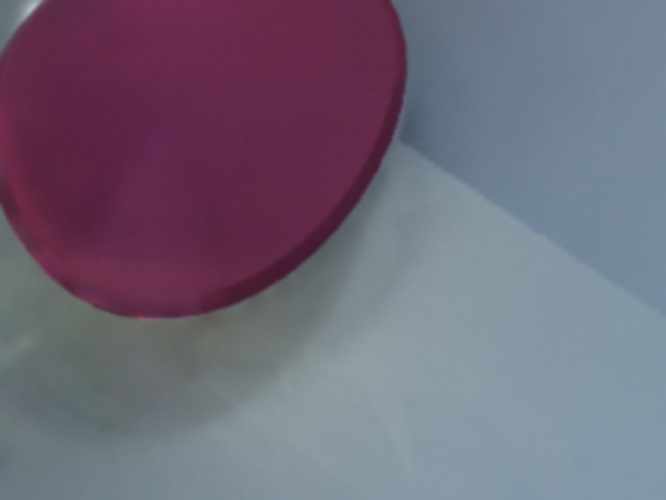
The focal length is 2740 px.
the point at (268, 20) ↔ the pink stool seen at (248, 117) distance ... 0.06 m.
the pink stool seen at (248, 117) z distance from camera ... 1.39 m.
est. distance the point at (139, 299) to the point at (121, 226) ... 0.04 m.
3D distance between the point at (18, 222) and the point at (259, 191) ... 0.12 m.
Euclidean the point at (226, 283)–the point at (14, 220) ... 0.11 m.
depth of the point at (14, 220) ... 1.36 m.
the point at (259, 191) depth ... 1.37 m.
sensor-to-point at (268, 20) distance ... 1.41 m.
